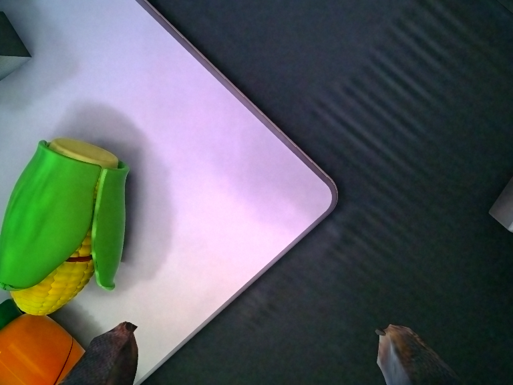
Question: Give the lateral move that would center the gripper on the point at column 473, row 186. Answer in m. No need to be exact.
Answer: Seen from the wrist camera, the point at column 473, row 186 is offset from the fingertips by 0.09 m to the right.

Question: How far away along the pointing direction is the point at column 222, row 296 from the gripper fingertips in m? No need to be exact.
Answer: To be level with the point at column 222, row 296, the gripper must still advance 0.06 m.

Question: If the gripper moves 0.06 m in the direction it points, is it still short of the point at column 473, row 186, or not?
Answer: yep

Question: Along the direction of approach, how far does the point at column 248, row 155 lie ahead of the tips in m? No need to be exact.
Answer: The point at column 248, row 155 lies ahead of the gripper tips, along the gripper axis, by 0.08 m.

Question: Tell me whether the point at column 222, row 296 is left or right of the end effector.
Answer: For alignment with the point at column 222, row 296, the direction of travel is left.

